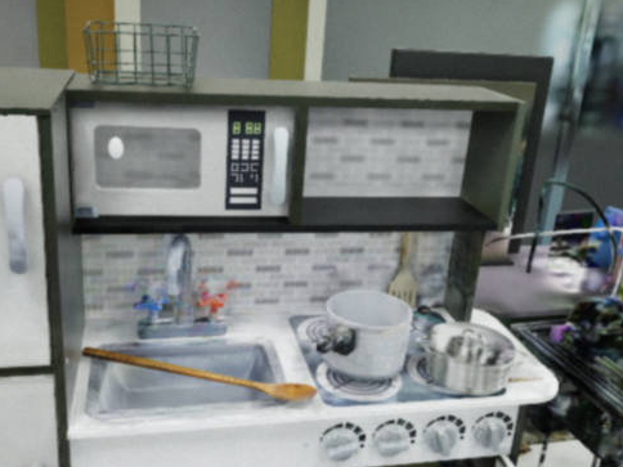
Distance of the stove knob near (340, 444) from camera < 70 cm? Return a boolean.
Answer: False
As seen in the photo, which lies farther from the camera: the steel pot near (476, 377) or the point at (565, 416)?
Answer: The point at (565, 416).
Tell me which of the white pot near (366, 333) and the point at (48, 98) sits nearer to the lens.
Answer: The point at (48, 98).
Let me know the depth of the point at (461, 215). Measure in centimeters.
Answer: 102.3 cm.
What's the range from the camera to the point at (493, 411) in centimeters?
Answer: 94.1 cm.
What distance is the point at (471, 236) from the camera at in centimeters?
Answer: 107.8 cm.
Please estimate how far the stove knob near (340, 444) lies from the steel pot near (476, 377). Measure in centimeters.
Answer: 19.8 cm.
